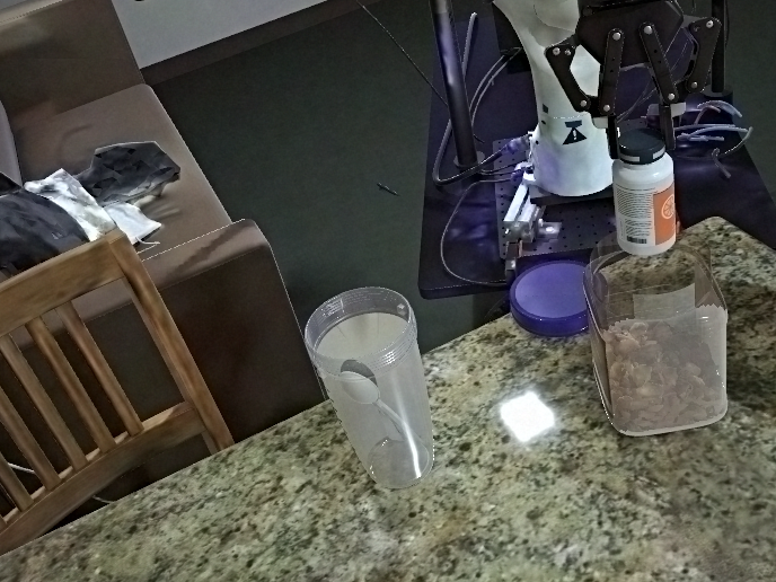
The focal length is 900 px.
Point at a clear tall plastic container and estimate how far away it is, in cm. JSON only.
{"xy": [350, 324], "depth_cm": 85.3}
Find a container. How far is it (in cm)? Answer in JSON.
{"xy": [679, 331], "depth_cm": 78.1}
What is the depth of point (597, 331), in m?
0.83
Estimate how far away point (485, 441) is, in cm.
90.1
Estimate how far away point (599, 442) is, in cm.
86.9
